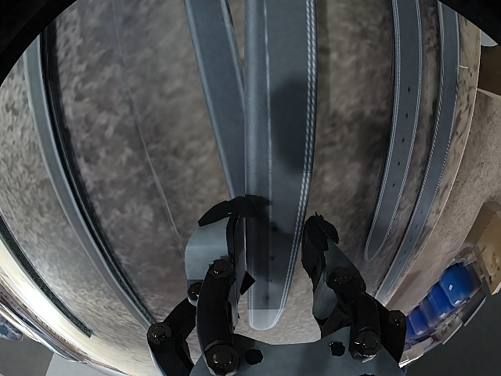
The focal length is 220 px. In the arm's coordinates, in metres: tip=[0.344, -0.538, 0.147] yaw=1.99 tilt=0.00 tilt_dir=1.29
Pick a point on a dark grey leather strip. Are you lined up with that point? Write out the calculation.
Dark grey leather strip: pixel (441, 141)
Where the gripper would land: (265, 169)
Offset right in the image ≈ 0.200 m
Offset up in the image ≈ 0.042 m
Image right, in the arm's axes = (cos(yaw), sin(yaw)) = (cos(1.99), sin(1.99)) = (-0.407, 0.913)
Image up, in the arm's axes = (-sin(yaw), cos(yaw)) = (-0.913, -0.407)
Move = offset right × image right + offset up × image up = 0.200 × (-0.407, 0.913) + 0.042 × (-0.913, -0.407) = (-0.120, 0.166) m
Goal = tip + move = (0.344, -0.538) + (-0.120, 0.166) = (0.224, -0.372) m
Distance to move = √((-0.120)² + 0.166²) = 0.205 m
Lined up (within 0.02 m)? 0.205 ≥ 0.02, so no
